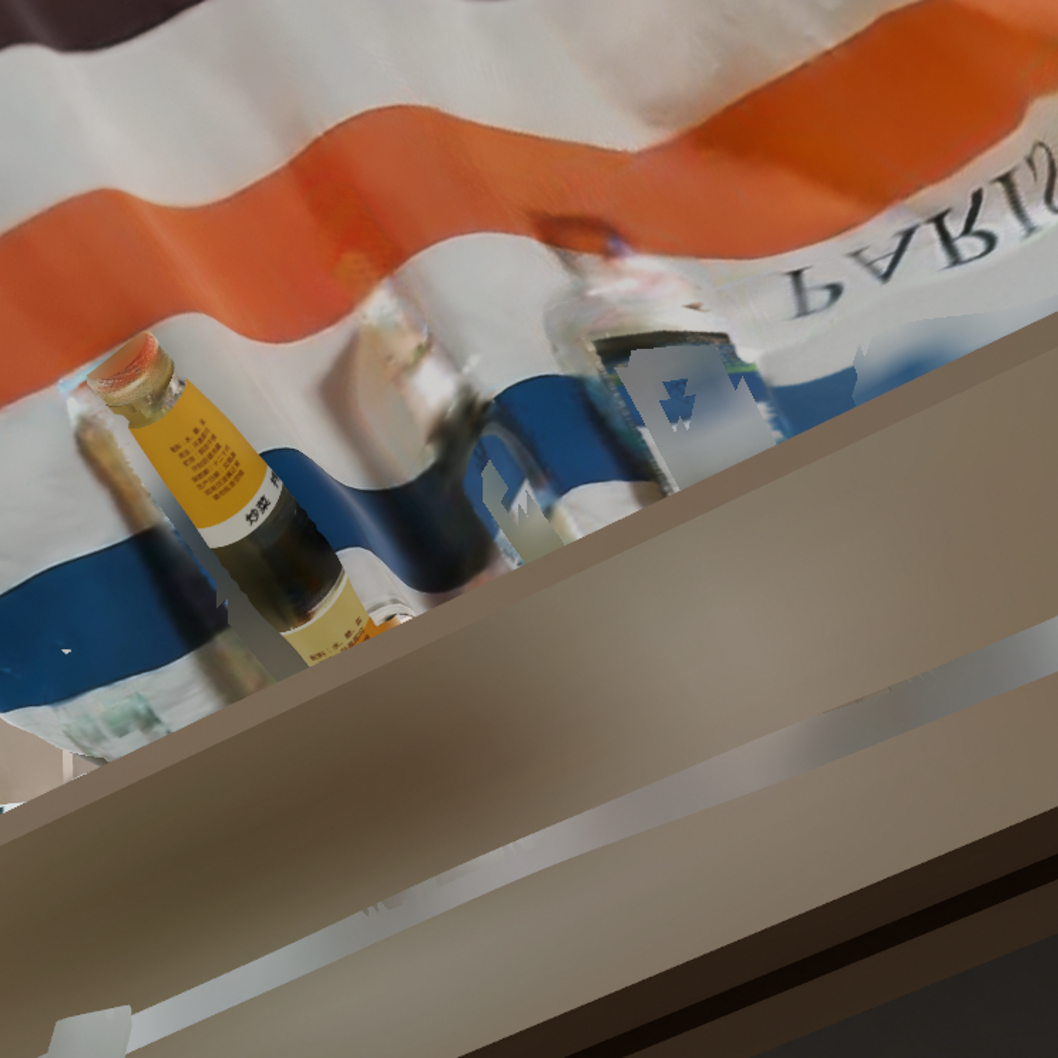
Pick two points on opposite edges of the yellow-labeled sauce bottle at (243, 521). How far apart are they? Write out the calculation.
Real size ≈ 4.3 cm
Edge pixels: (211, 549), (285, 487)
Size in pixels = sqrt((285 - 211)^2 + (549 - 487)^2) = 97 px
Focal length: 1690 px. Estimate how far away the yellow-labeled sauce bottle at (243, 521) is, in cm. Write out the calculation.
Depth = focal length * real size / size in pixels = 1690 * 4.3 / 97 = 74.9 cm
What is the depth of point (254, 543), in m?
0.74
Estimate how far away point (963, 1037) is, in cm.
124.1
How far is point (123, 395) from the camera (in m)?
0.69
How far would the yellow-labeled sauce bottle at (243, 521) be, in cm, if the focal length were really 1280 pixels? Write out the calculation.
Depth = focal length * real size / size in pixels = 1280 * 4.3 / 97 = 56.7 cm
